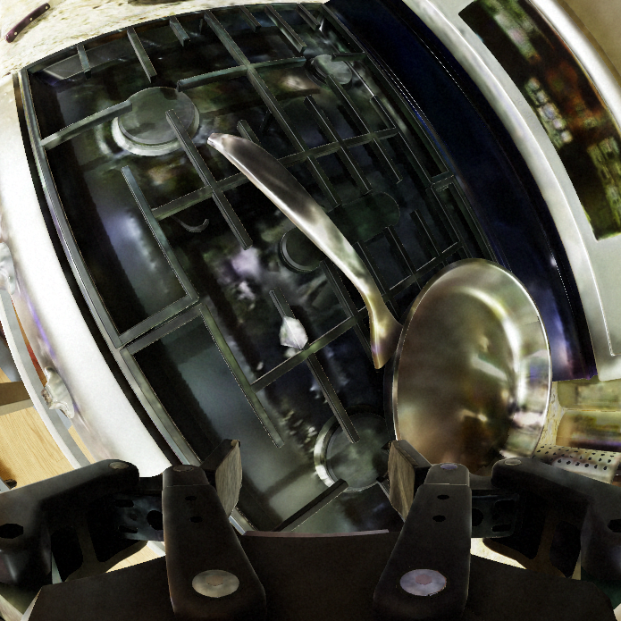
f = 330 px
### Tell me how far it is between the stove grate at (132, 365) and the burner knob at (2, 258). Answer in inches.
It comes to 6.3in.

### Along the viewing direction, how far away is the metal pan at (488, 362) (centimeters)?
Around 36.8cm.

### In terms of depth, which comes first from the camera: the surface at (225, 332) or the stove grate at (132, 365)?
Should be the stove grate at (132, 365).

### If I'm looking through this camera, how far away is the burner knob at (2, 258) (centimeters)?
19.8cm.

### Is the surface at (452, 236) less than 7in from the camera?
no

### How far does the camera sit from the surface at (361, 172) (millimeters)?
Approximately 331mm.

